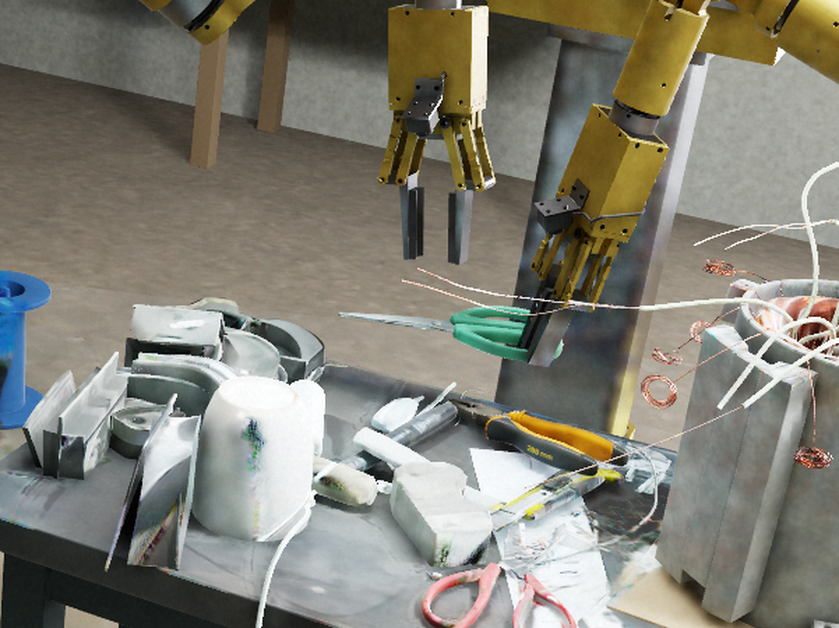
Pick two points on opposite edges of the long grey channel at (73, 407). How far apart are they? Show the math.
True span ≈ 7.2 cm
Edges: (49, 389), (110, 435)
Apparent span = √((110 - 49)² + (435 - 389)²) = 76 px
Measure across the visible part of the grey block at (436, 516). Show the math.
True span ≈ 5.5 cm
Edges: (408, 535), (465, 499)
Apparent span = √((465 - 408)² + (535 - 499)²) = 67 px
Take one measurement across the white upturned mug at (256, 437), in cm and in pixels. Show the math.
True span ≈ 13.6 cm
Edges: (246, 541), (263, 376)
Apparent span = √((263 - 246)² + (541 - 376)²) = 166 px
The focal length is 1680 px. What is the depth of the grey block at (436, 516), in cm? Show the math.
Distance from the camera = focal length × true span / apparent span = 1680 × 5.5 / 67 = 137.9 cm
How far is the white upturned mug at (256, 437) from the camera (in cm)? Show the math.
Distance from the camera = focal length × true span / apparent span = 1680 × 13.6 / 166 = 137.6 cm
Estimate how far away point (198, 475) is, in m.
1.37
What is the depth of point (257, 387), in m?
1.37
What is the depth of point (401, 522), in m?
1.41
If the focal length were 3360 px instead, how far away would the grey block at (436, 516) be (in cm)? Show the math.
Distance from the camera = focal length × true span / apparent span = 3360 × 5.5 / 67 = 275.8 cm
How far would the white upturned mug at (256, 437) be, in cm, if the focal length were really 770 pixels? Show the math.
Distance from the camera = focal length × true span / apparent span = 770 × 13.6 / 166 = 63.1 cm
